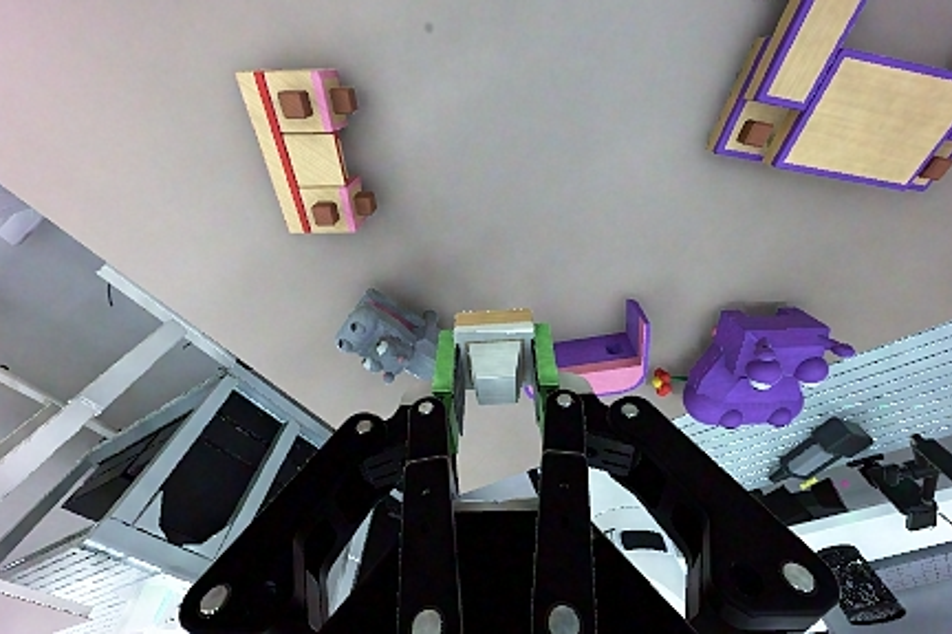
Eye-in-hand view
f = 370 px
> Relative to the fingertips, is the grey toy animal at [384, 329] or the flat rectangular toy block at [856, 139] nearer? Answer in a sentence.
It's the grey toy animal.
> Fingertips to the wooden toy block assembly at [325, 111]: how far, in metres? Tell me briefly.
Around 0.177 m, I'd say.
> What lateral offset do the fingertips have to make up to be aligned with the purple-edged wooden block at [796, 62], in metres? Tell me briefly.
From here, 0.167 m to the right.
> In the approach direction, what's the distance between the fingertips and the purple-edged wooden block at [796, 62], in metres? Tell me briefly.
Roughly 0.125 m ahead of the tips.
